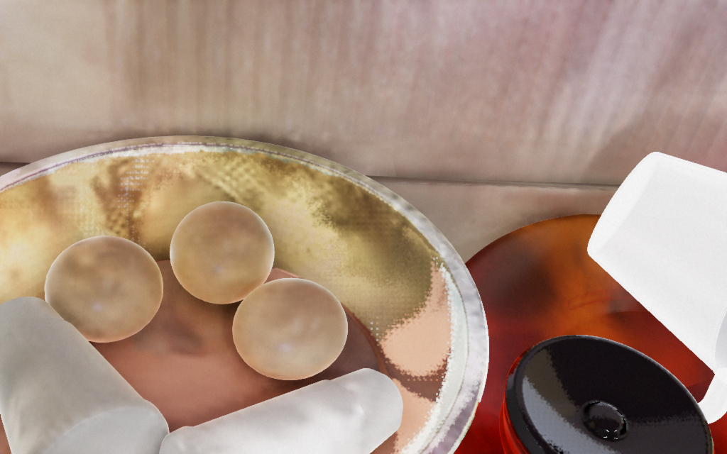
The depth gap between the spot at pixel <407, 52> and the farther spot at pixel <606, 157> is 2.0 in.
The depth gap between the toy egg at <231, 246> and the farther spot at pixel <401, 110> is 1.7 in.
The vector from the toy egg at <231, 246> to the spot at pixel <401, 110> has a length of 3.9 in.
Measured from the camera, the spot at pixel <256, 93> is 11.6 in away.
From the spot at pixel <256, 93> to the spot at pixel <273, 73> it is 0.5 in.
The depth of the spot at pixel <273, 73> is 11.4 in.
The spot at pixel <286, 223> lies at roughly 12.1 in from the camera.
